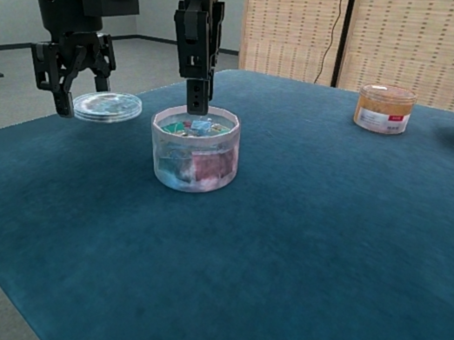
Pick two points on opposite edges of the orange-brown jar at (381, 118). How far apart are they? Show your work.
Physical size: about 4.8 cm
Edge pixels: (379, 132), (385, 103)
Apparent size = sqrt((385 - 379)^2 + (132 - 103)^2) = 30 px
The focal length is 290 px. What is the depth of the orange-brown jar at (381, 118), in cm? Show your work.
Depth = focal length * physical size / apparent size = 290 * 4.8 / 30 = 46.4 cm
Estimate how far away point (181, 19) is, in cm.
21.6
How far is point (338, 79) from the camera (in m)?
1.161
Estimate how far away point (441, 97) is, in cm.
99.1
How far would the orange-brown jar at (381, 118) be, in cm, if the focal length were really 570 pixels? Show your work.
Depth = focal length * physical size / apparent size = 570 * 4.8 / 30 = 91.2 cm
